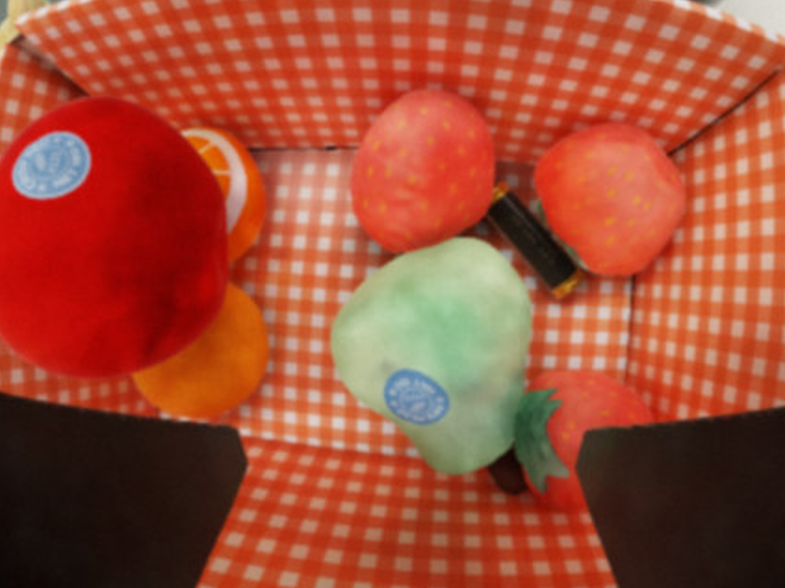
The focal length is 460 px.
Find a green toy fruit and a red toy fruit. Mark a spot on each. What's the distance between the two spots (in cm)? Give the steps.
Green toy fruit: at (403, 336), depth ≈ 12.8 cm
Red toy fruit: at (431, 167), depth ≈ 13.5 cm
Offset in the image plane ≈ 5.0 cm
Depth offset = 13.5 - 12.8 = 0.7 cm
Straight-line distance = sqrt(offset in the image plane^2 + depth offset^2) = sqrt(5.0^2 + 0.7^2) = 5.0 cm
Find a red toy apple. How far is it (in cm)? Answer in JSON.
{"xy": [71, 188], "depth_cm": 8.2}
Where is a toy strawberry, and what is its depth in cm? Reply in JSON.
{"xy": [626, 212], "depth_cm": 13.9}
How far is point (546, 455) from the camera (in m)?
0.139
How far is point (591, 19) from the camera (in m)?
0.104
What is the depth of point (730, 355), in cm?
12.7
